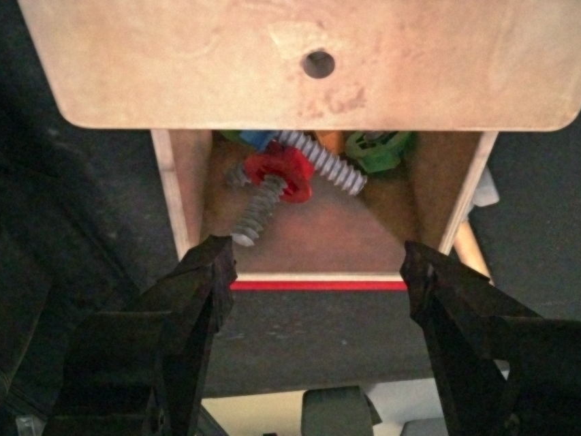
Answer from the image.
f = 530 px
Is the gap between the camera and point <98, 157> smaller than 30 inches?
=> yes
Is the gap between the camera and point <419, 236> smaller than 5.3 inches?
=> no
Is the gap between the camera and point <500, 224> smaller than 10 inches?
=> no
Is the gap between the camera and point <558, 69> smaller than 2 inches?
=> no
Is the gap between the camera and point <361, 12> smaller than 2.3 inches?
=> no
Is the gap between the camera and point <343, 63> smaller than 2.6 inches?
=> no
